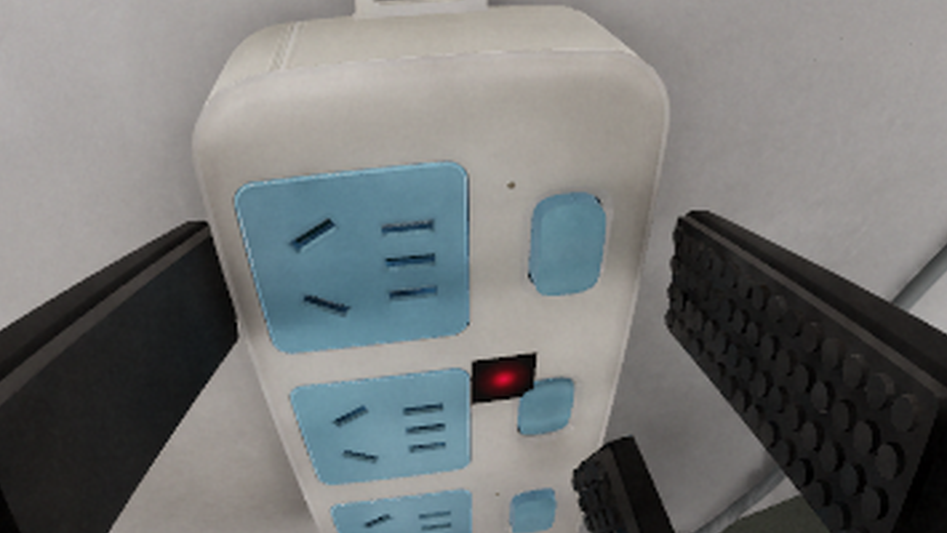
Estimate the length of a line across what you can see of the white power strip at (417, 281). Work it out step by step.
Actual size ~ 7.0 cm
Endpoints: (243, 331), (652, 214)
Size in the image = sqrt((652 - 243)**2 + (331 - 214)**2) = 425 px
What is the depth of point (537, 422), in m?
0.124
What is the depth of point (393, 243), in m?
0.091
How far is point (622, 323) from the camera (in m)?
0.111
